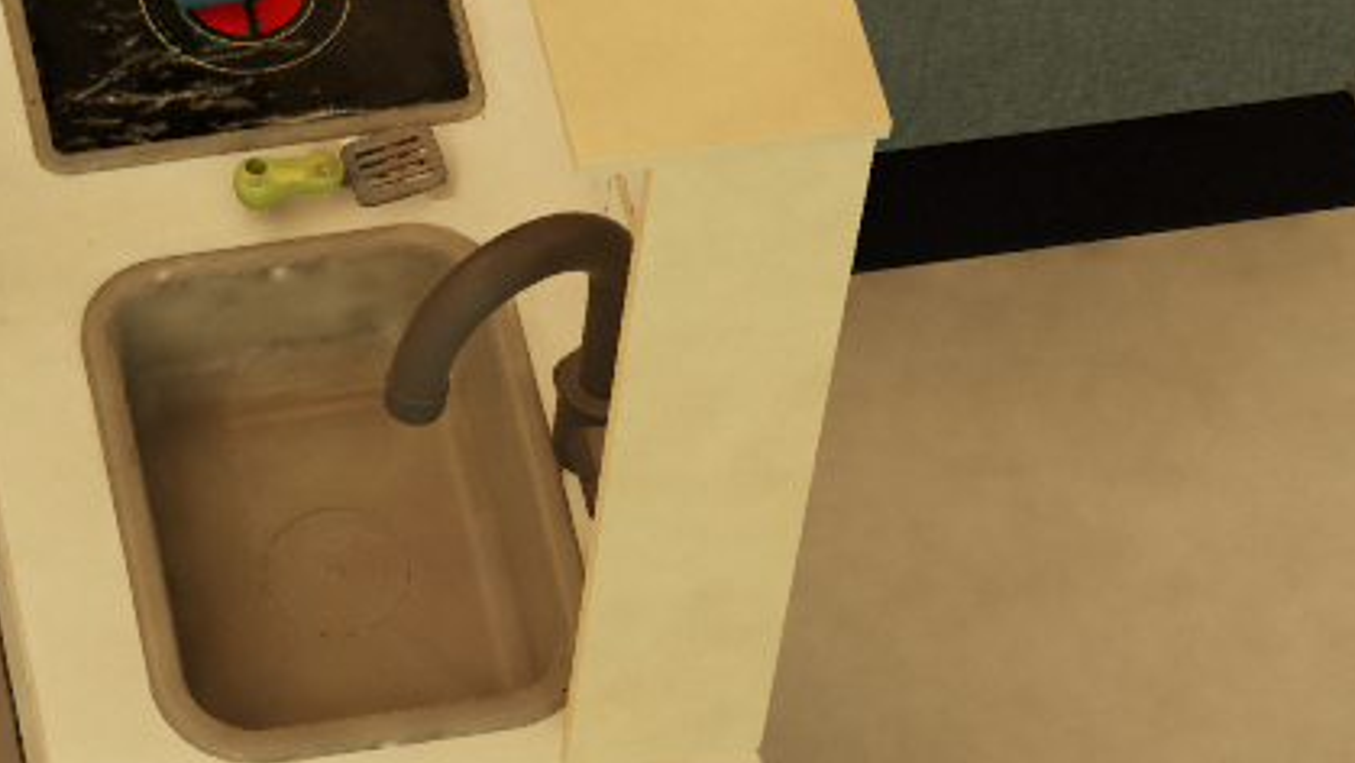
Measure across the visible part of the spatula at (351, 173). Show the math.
Real size ≈ 9.2 cm
Edge pixels: (236, 196), (442, 156)
Size in the image = √((442 − 236)² + (196 − 156)²) = 210 px
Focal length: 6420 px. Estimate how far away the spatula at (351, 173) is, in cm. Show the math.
Depth = focal length × real size ÷ size in the image = 6420 × 9.2 ÷ 210 = 281.3 cm
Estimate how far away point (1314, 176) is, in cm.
357.1
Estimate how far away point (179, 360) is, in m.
2.714
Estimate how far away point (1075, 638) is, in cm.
338.1
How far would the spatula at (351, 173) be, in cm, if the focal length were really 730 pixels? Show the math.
Depth = focal length × real size ÷ size in the image = 730 × 9.2 ÷ 210 = 32.0 cm
